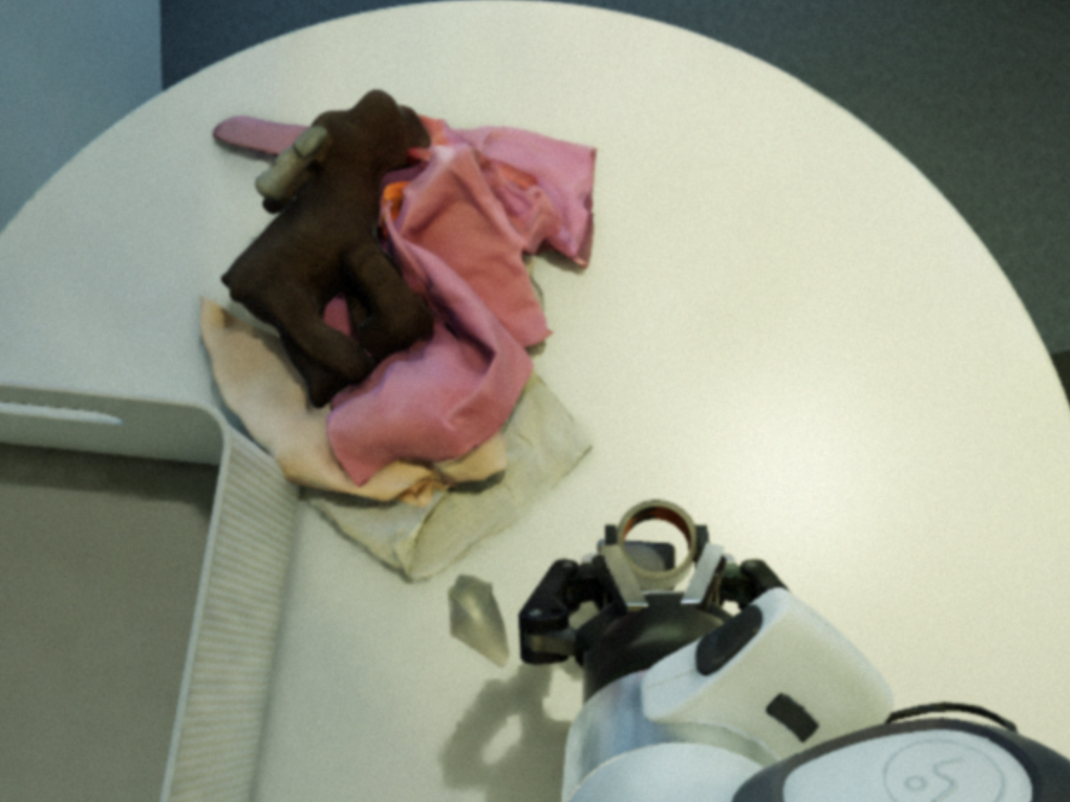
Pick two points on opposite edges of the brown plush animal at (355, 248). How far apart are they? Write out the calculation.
Real size ≈ 15.9 cm
Opposite edges: (281, 151), (422, 335)
Size in pixels = √((422 − 281)² + (335 − 151)²) = 232 px
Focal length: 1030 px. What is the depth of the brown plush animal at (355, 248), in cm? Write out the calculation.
Depth = focal length × real size / size in pixels = 1030 × 15.9 / 232 = 70.6 cm
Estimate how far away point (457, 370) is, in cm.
70.8
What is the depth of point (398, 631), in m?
0.744
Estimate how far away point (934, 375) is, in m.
0.772
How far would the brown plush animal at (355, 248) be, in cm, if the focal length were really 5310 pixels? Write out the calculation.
Depth = focal length × real size / size in pixels = 5310 × 15.9 / 232 = 363.9 cm
